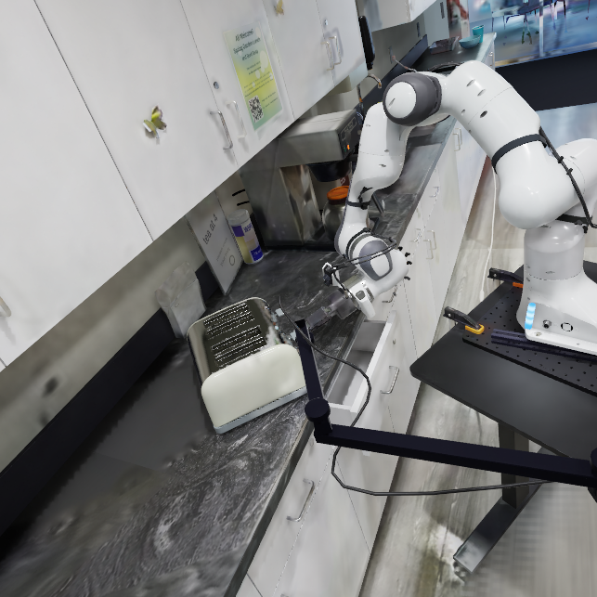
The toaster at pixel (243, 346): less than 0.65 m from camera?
no
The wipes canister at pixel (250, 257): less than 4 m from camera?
yes
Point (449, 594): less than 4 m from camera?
yes
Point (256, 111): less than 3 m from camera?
yes
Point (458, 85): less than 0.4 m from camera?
no
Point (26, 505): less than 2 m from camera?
yes
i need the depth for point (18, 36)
0.76 m
